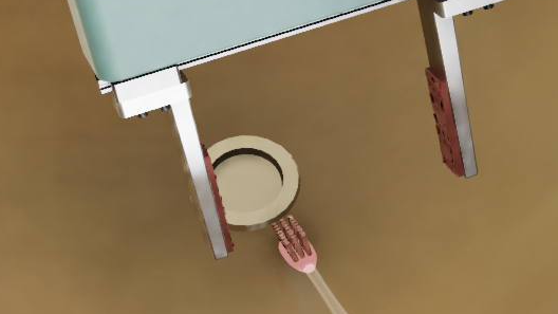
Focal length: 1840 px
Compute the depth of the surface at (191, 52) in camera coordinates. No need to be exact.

About 62 cm

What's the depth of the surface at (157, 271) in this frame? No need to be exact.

About 83 cm

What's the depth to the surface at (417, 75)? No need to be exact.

About 87 cm

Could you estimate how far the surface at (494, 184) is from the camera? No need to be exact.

About 82 cm

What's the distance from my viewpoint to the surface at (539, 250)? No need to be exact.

About 78 cm

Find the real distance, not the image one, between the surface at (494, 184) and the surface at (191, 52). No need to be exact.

About 24 cm

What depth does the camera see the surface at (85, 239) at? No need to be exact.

About 83 cm

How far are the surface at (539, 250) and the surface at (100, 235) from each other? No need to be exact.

About 20 cm

